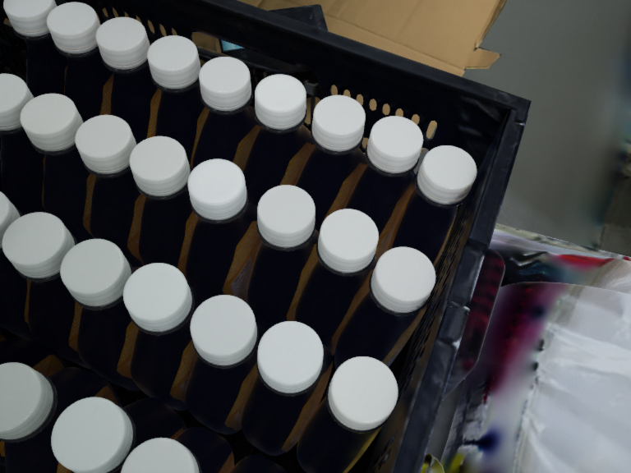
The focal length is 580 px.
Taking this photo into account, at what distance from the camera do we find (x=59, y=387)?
34.7 cm

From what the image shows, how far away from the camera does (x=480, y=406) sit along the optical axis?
0.41 m

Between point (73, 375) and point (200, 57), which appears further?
point (200, 57)

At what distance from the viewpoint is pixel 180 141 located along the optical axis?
0.46 metres

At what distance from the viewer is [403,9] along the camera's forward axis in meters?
0.69

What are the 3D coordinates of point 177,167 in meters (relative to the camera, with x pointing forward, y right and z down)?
(0.373, -0.089, -0.044)

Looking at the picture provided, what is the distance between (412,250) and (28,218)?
0.23 m

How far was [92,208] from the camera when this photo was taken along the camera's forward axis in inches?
16.79

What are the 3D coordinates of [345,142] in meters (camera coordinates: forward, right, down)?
(0.401, 0.021, -0.065)

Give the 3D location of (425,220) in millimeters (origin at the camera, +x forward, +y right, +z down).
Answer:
(416, 79, -12)

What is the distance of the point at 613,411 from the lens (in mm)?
364

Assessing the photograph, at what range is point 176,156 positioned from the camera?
37.7 centimetres

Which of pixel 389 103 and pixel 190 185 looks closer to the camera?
pixel 190 185

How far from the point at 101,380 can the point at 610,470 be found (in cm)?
32.3

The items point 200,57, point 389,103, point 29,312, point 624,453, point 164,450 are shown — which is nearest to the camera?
point 164,450

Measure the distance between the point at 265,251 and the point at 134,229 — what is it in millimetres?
111

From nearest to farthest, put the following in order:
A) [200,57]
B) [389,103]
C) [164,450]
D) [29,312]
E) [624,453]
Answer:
[164,450] → [624,453] → [29,312] → [389,103] → [200,57]

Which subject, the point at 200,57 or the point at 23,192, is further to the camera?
the point at 200,57

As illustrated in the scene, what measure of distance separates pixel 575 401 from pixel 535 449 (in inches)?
1.64

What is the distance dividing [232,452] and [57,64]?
0.34 m

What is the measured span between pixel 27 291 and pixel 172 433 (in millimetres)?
141

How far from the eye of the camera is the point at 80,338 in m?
0.38

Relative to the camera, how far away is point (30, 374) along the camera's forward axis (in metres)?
0.30
